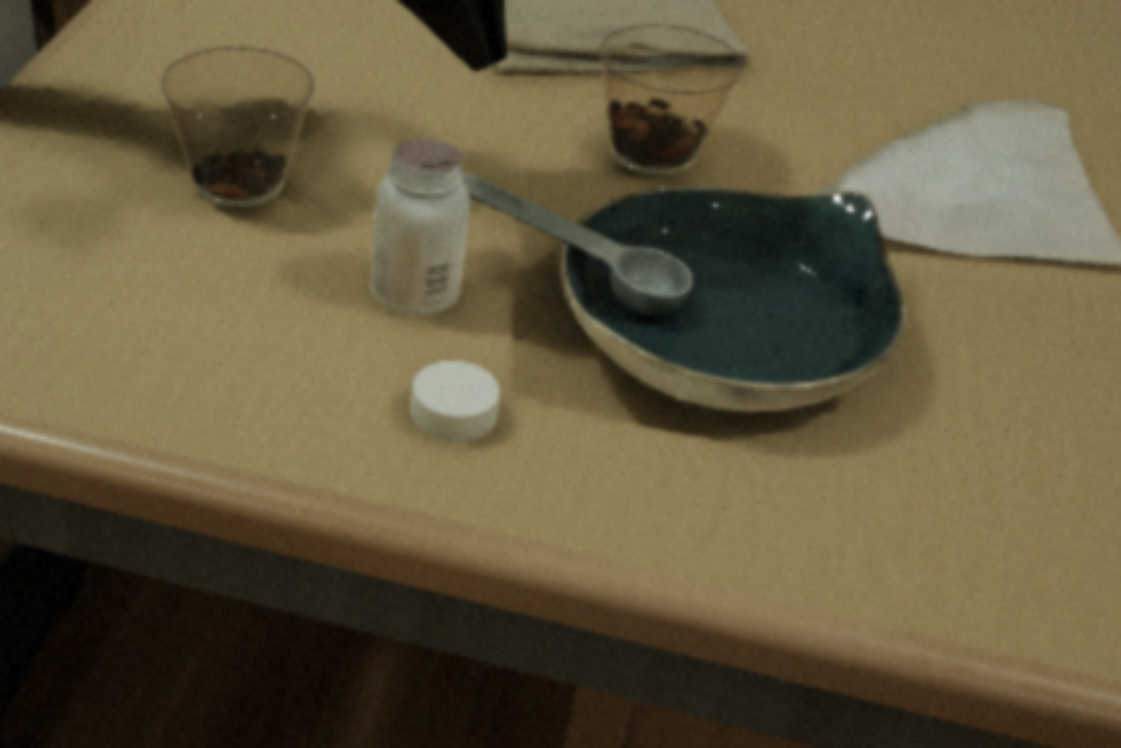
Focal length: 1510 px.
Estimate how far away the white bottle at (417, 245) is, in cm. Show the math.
Real span ≈ 9.6 cm
Edge pixels: (410, 315), (430, 139)
Span in pixels = √((430 − 410)² + (315 − 139)²) = 177 px
Depth = focal length × real span / span in pixels = 1510 × 9.6 / 177 = 81.9 cm
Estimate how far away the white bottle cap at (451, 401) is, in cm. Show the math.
Real span ≈ 4.4 cm
Edge pixels: (410, 401), (498, 401)
Span in pixels = 498 − 410 = 88 px
Depth = focal length × real span / span in pixels = 1510 × 4.4 / 88 = 75.5 cm
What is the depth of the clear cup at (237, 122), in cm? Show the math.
Real span ≈ 9.9 cm
Edge pixels: (237, 47), (237, 205)
Span in pixels = 205 − 47 = 158 px
Depth = focal length × real span / span in pixels = 1510 × 9.9 / 158 = 94.6 cm
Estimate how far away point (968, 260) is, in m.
0.898
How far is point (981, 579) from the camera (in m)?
0.695
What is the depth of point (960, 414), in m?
0.786
